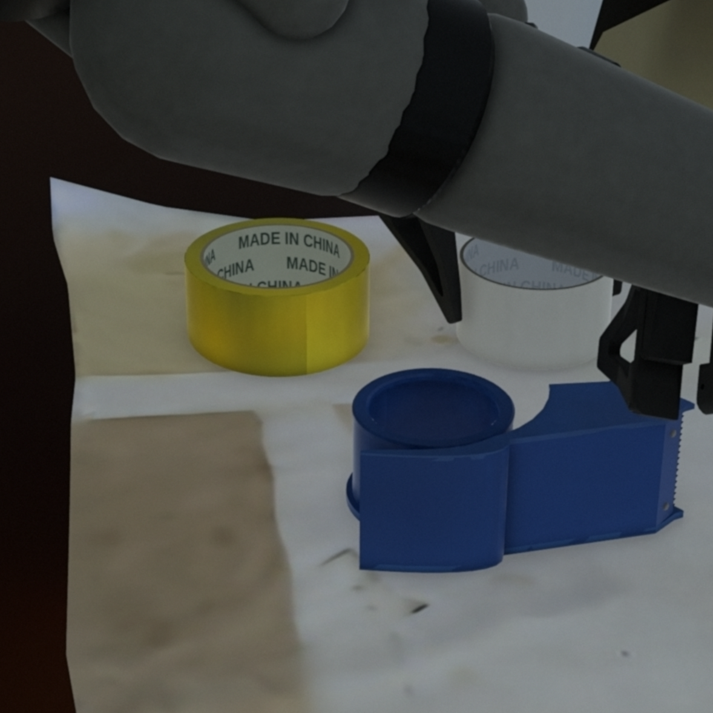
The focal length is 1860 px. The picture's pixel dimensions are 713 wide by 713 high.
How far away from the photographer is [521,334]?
94.3cm

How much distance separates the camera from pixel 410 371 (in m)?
0.849

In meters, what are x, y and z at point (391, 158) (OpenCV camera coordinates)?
(0.009, -0.052, 0.487)

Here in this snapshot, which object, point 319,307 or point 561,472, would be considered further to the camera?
point 319,307

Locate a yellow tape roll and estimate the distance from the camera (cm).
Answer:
[253, 305], 92.4 cm

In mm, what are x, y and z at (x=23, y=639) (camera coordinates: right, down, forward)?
(-280, 239, 1567)

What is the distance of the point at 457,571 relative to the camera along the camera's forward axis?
79.0 cm

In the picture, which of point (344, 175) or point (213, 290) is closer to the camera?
point (344, 175)

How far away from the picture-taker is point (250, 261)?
100.2 centimetres

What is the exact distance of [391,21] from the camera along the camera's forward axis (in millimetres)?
475

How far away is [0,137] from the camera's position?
2.586 meters

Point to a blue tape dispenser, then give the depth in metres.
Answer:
(417,449), 0.791 metres

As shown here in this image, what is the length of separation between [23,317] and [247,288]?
3.980 ft

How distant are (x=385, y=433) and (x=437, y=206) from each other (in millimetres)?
301

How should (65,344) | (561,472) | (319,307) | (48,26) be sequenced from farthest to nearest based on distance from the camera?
(65,344) > (319,307) > (561,472) > (48,26)

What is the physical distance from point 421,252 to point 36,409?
39.85 inches

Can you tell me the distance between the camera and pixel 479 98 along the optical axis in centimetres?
48.6

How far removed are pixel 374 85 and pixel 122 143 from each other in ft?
7.005

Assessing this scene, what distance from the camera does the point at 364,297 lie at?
0.957 m
